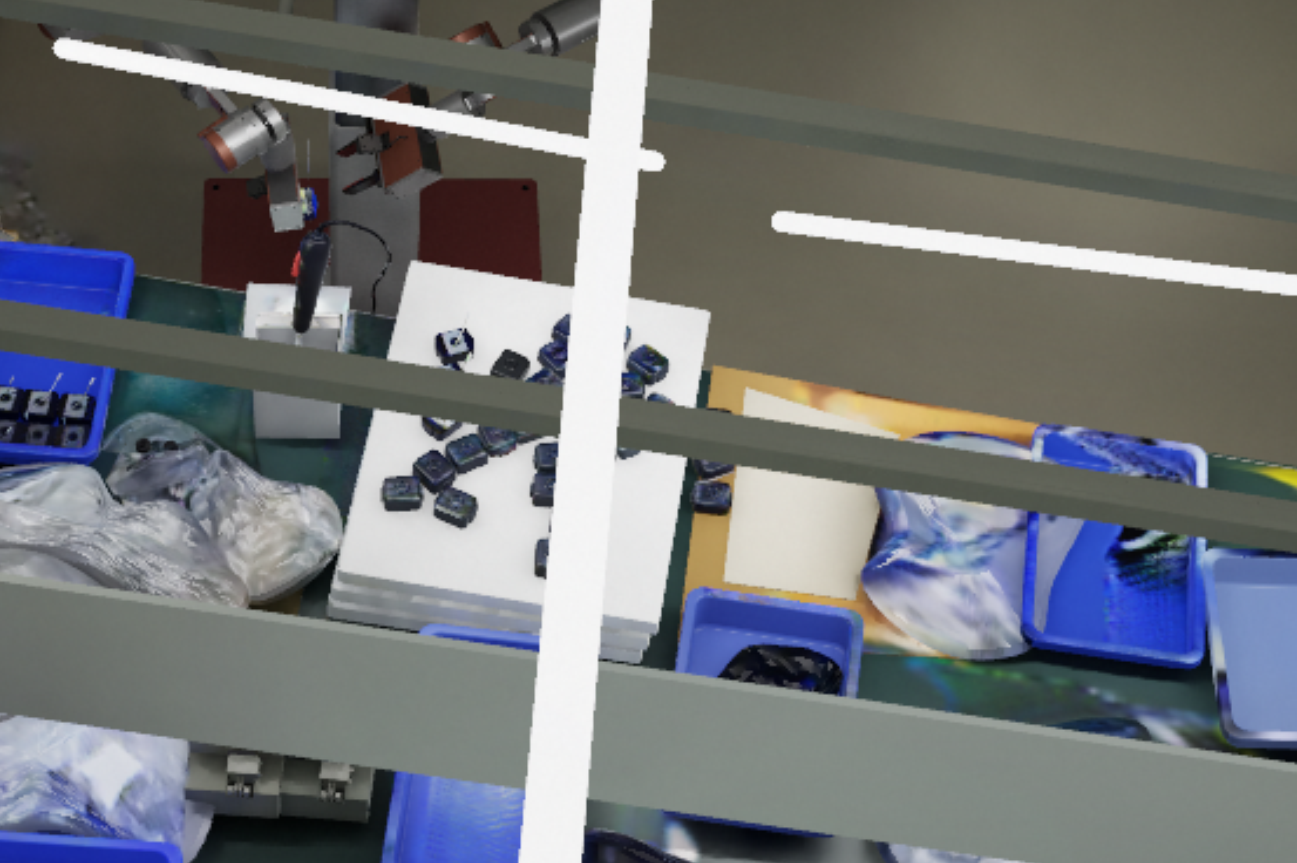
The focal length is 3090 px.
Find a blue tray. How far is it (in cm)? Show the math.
Location: (1110, 582)
Endpoints: (1022, 578), (1205, 604)
Size in the image = √((1205 - 1022)² + (604 - 578)²) = 185 px
Physical size ≈ 27.2 cm
Depth = focal length × physical size / size in the image = 3090 × 27.2 / 185 = 454.3 cm
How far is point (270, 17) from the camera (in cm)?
357.9
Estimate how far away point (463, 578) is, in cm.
437.2
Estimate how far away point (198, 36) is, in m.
3.571
